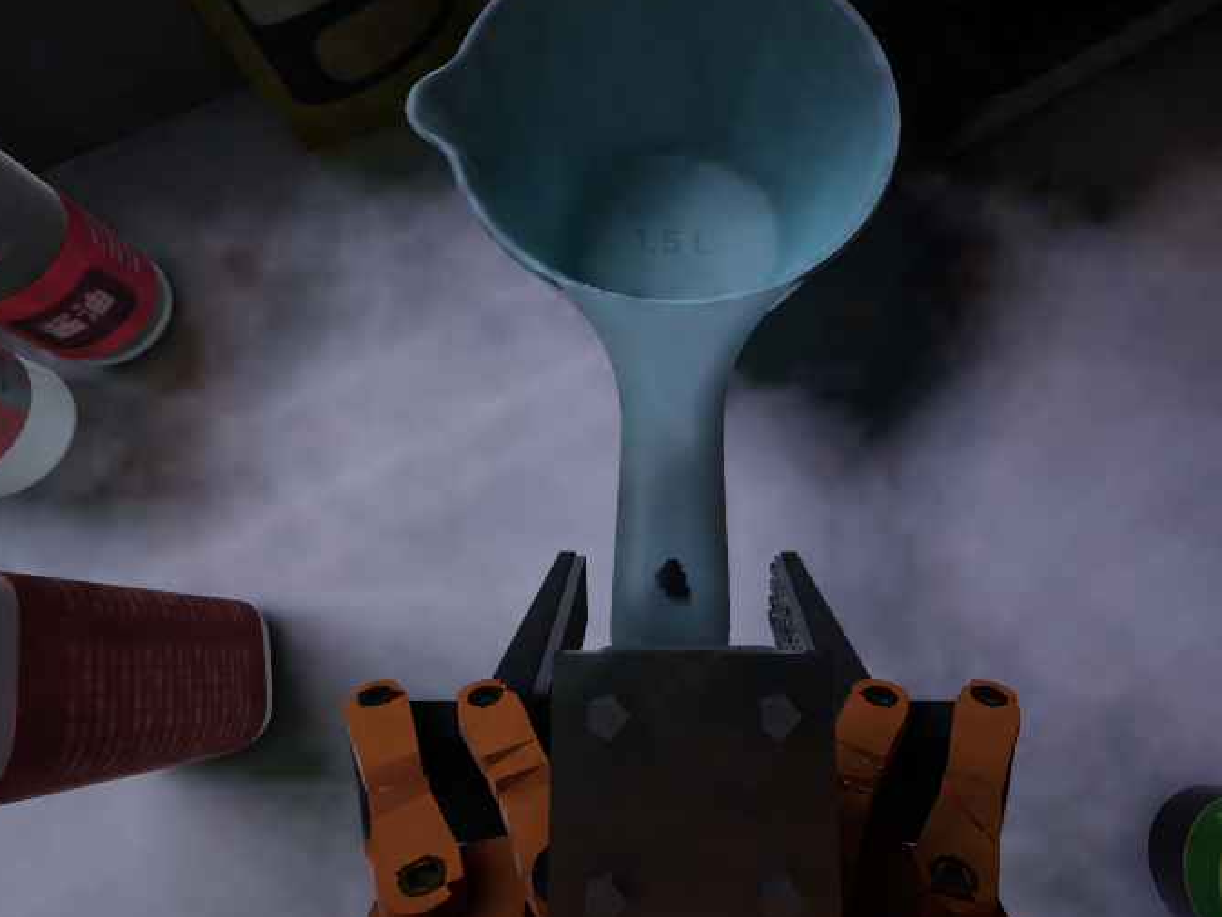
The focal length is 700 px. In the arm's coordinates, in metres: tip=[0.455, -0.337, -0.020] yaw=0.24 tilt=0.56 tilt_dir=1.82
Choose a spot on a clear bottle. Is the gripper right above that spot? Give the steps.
Clear bottle: at (117, 291)
Spot straight below the gripper: (677, 586)
Error right in the picture: about -0.251 m
Error up in the picture: about 0.139 m
Picture right, in the arm's axes = (cos(yaw), sin(yaw)) = (cos(0.24), sin(0.24)) = (0.971, 0.238)
Picture up, in the arm's axes = (-sin(yaw), cos(yaw)) = (-0.238, 0.971)
Move = error right * picture right + error up * picture up = -0.251 * (0.971, 0.238) + 0.139 * (-0.238, 0.971) = (-0.277, 0.075) m
Goal = tip + move = (0.455, -0.337) + (-0.277, 0.075) = (0.178, -0.262) m
Distance to move = sqrt((-0.277)^2 + 0.075^2) = 0.287 m
Lined up (within 0.02 m)? 0.287 >= 0.02, so no
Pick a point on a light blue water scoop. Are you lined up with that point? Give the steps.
Light blue water scoop: at (625, 104)
Spot straight below the gripper: (677, 586)
Error right in the picture: about -0.024 m
Error up in the picture: about 0.247 m
Picture right, in the arm's axes = (cos(yaw), sin(yaw)) = (cos(0.24), sin(0.24)) = (0.971, 0.238)
Picture up, in the arm's axes = (-sin(yaw), cos(yaw)) = (-0.238, 0.971)
Move = error right * picture right + error up * picture up = -0.024 * (0.971, 0.238) + 0.247 * (-0.238, 0.971) = (-0.082, 0.234) m
Goal = tip + move = (0.455, -0.337) + (-0.082, 0.234) = (0.373, -0.103) m
Distance to move = sqrt((-0.082)^2 + 0.234^2) = 0.248 m
Lined up (within 0.02 m)? 0.248 >= 0.02, so no
